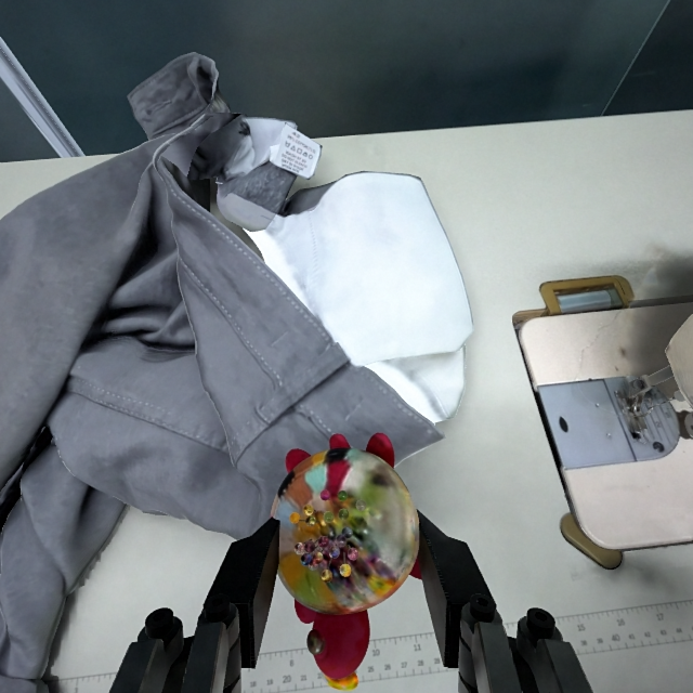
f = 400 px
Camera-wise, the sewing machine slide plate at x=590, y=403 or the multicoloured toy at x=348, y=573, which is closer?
The multicoloured toy.
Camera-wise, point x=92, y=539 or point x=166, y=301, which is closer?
Point x=92, y=539.
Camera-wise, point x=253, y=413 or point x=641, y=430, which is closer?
Point x=253, y=413.
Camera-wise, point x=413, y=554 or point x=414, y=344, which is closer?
Point x=413, y=554.
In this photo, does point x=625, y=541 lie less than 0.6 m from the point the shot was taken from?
Yep.
